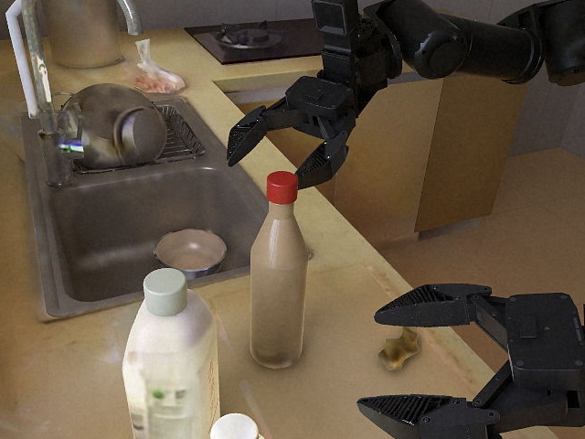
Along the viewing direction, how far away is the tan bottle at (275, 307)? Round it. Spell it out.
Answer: Twenty-four inches.
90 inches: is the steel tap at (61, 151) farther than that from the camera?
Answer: Nope.
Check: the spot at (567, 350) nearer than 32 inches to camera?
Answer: Yep.
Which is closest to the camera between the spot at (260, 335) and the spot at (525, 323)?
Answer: The spot at (525, 323).
